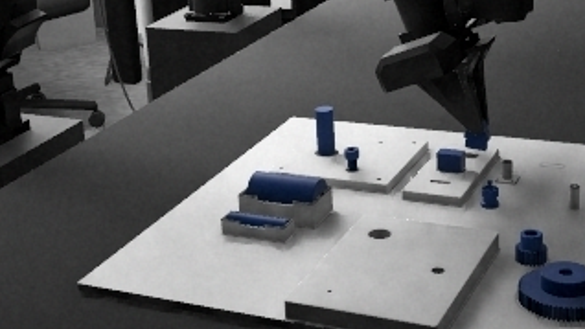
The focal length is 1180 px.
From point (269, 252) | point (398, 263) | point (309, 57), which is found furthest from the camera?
point (309, 57)

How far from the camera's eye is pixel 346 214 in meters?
0.950

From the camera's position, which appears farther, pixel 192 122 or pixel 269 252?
pixel 192 122

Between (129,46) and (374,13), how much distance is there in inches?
47.88

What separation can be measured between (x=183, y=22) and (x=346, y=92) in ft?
1.362

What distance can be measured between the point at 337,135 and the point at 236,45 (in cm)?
47.9

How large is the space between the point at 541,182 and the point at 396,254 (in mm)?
202

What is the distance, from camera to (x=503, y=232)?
35.55 inches

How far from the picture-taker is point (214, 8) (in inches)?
62.73

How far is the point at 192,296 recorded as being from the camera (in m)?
0.830

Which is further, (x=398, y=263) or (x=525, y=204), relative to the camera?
(x=525, y=204)

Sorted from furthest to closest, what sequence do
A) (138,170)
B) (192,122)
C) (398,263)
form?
(192,122) > (138,170) > (398,263)

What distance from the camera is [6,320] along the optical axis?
0.825 meters

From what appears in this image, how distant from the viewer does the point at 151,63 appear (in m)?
1.613

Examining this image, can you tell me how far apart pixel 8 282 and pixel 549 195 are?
43.3cm

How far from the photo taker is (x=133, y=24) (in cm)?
268.3

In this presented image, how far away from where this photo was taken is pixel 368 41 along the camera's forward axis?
1.455 meters

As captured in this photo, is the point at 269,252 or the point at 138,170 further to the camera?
the point at 138,170

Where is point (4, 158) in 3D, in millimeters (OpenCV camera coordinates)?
(-281, -5, 1139)

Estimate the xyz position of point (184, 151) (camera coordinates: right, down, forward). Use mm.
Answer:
(-103, -12, 1124)

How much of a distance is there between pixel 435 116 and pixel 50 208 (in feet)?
1.307

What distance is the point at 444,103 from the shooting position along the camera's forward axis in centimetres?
100.6

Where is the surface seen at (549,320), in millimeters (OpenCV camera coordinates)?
(165, 101, 775)
